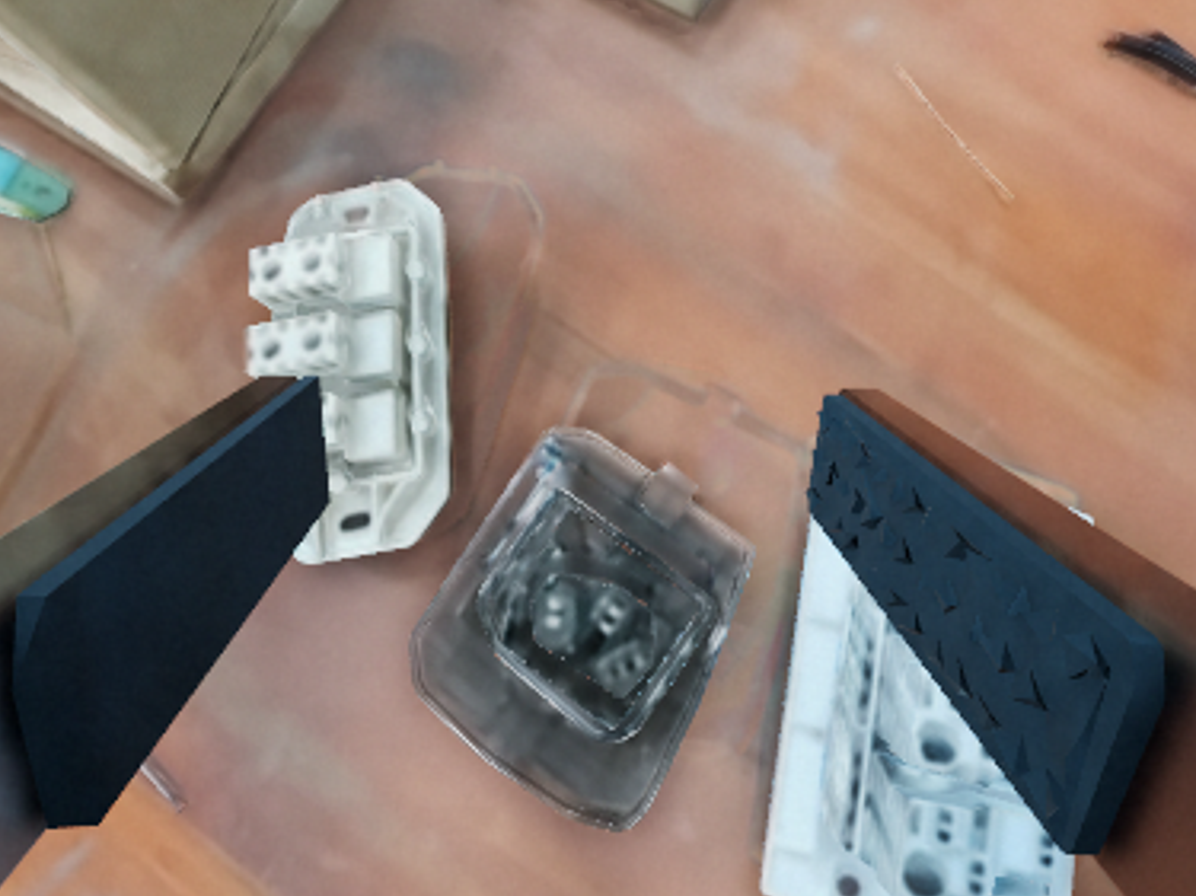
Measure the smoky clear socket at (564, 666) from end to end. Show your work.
True span ~ 8.8 cm
Endpoints: (497, 769), (688, 478)
Span in the image = sqrt((688 - 497)**2 + (769 - 478)**2) = 348 px
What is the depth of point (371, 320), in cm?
16.8
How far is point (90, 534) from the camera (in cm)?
5.3
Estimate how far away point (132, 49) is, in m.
0.152
